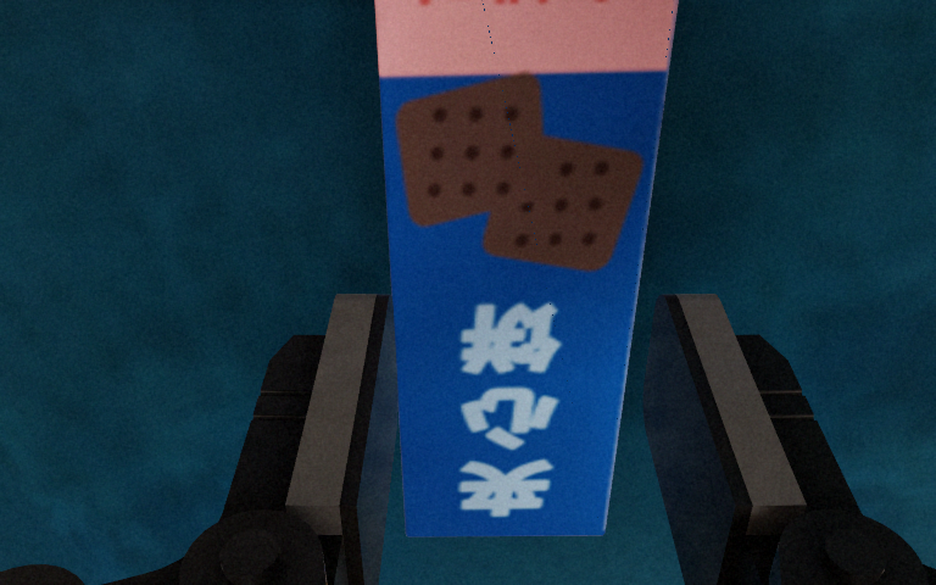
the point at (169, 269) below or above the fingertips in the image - above
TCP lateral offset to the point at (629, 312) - right: 2.7 centimetres
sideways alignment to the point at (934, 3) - right: 9.7 centimetres
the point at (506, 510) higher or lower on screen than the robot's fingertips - lower
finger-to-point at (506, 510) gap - 11.8 centimetres
